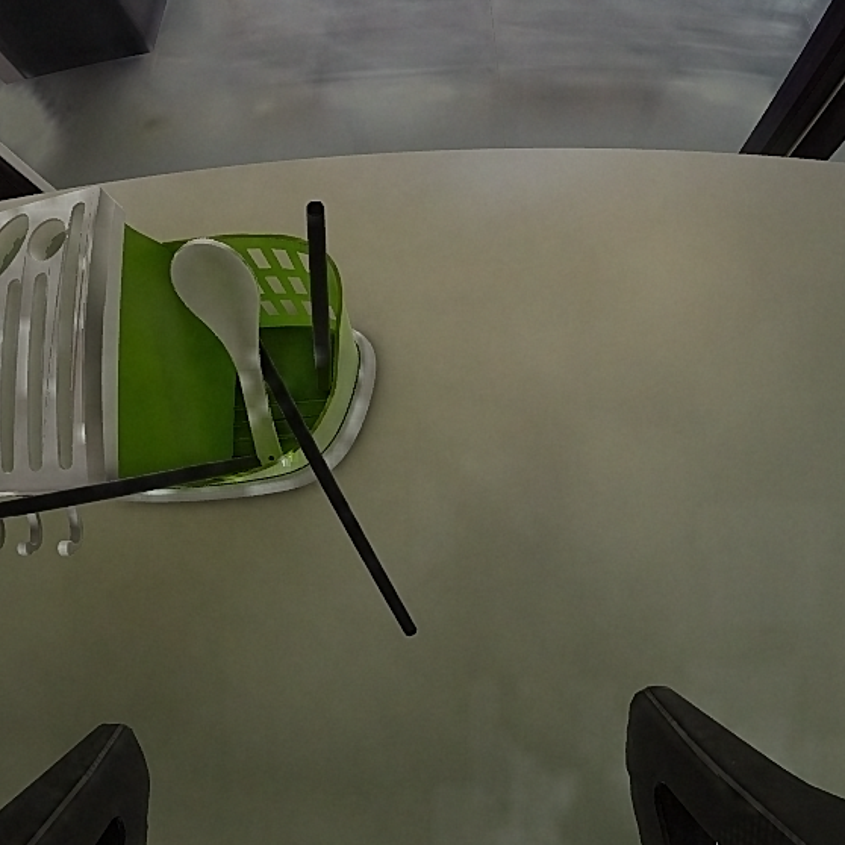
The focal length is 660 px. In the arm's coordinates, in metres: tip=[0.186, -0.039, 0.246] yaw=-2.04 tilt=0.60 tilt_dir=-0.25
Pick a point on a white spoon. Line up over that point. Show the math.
White spoon: at (208, 276)
Where the gripper would land: (448, 579)
Gap right in the image ≈ -0.103 m
Gap up in the image ≈ 0.159 m
Image right, in the arm's axes = (cos(yaw), sin(yaw)) = (cos(-2.04), sin(-2.04)) = (-0.452, -0.892)
Image up, in the arm's axes = (-sin(yaw), cos(yaw)) = (0.892, -0.452)
Move = gap right * image right + gap up * image up = -0.103 * (-0.452, -0.892) + 0.159 * (0.892, -0.452) = (0.188, 0.020) m
Goal = tip + move = (0.186, -0.039) + (0.188, 0.020) = (0.374, -0.019) m
Length of the move = sqrt(0.188^2 + 0.020^2) = 0.189 m
Lined up before moving (within 0.02 m)? 0.189 >= 0.02, so no
